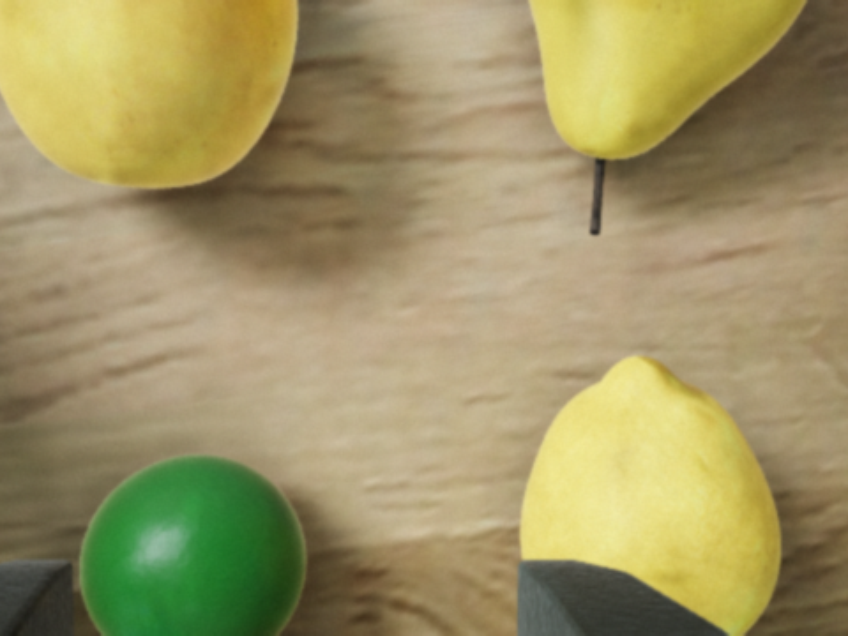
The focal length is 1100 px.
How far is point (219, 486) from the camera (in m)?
0.273
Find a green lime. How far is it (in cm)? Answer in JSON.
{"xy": [163, 541], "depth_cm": 26.5}
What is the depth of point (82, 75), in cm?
23.9
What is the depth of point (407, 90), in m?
0.307
